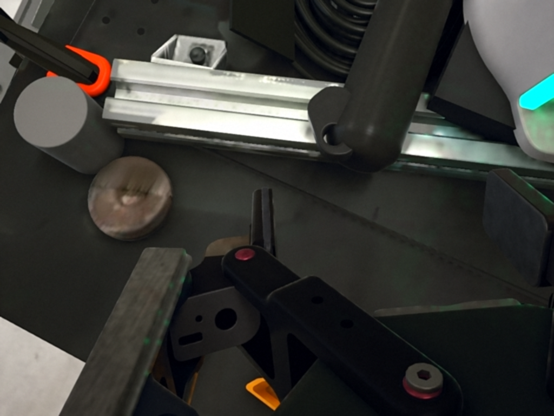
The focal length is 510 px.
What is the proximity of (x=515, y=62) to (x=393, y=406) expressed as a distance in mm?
235

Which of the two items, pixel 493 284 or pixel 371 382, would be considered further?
pixel 493 284

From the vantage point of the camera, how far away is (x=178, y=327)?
0.12 meters

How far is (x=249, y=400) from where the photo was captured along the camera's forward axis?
1.072 feet

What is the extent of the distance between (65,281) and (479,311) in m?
0.31

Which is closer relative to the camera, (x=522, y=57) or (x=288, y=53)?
(x=522, y=57)

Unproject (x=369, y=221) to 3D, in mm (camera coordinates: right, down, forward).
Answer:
(59, 9, 331)

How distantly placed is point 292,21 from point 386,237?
0.501 ft

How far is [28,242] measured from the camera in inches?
13.89

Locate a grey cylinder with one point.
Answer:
(40, 113)

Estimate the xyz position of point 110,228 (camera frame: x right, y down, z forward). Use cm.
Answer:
(-11.1, 1.4, 34.3)

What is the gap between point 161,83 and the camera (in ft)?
1.02

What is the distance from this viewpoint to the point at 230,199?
35.1cm

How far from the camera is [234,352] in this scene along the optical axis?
13.10 inches

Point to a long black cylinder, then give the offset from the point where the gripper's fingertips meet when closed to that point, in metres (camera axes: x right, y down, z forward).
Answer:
[360,108], offset (0.008, -0.045, 0.080)

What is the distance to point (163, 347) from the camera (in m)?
0.10

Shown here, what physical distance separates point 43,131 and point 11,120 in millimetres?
93

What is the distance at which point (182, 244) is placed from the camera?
34.7 cm
